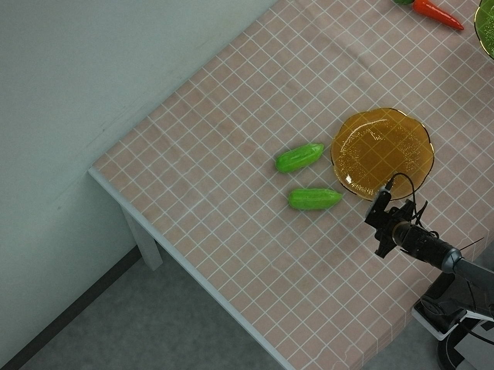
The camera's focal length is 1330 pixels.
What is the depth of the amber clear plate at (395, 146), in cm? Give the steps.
Physical size ≈ 24.4 cm
Edges: (332, 164), (430, 142)
Size in pixels = √((430 − 332)² + (164 − 142)²) = 100 px
Depth = focal length × physical size / size in pixels = 1330 × 24.4 / 100 = 324.5 cm
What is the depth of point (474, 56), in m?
3.323
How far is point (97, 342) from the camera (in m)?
3.897
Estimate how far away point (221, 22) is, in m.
3.259
